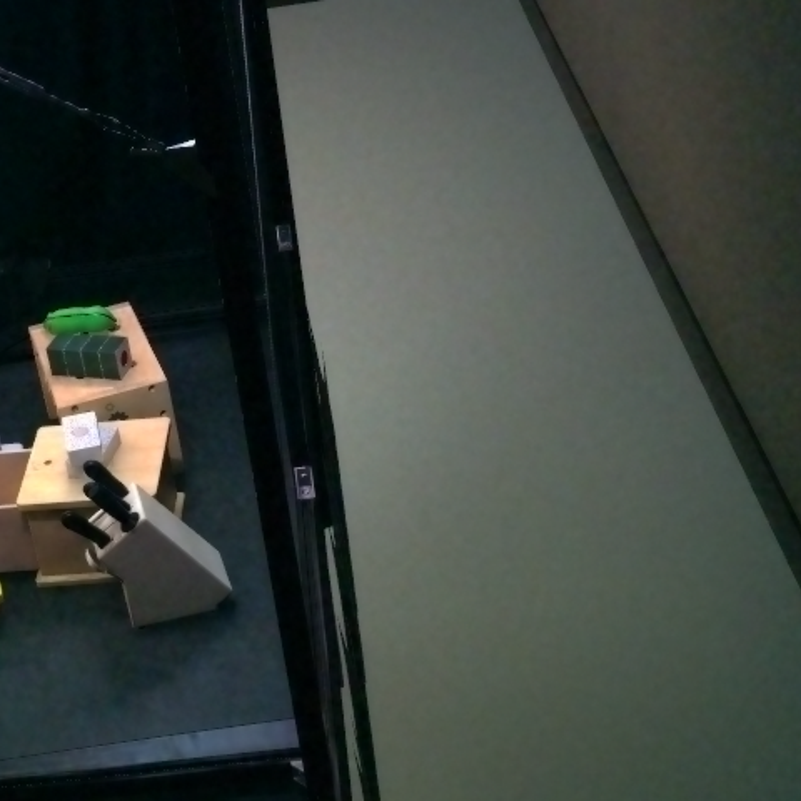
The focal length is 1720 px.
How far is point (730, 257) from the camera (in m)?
3.049
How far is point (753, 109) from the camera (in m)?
2.765
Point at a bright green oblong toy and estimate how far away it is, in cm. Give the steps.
Position in the image: (92, 322)
Edge pixels: (43, 326), (113, 321)
Span in the image = sqrt((113 - 43)**2 + (326 - 321)**2) = 70 px
Actual span ~ 8.3 cm
Distance = focal length * actual span / span in the image = 1720 * 8.3 / 70 = 203.9 cm
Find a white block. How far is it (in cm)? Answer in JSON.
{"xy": [75, 428], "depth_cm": 183.0}
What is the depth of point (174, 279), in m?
2.422
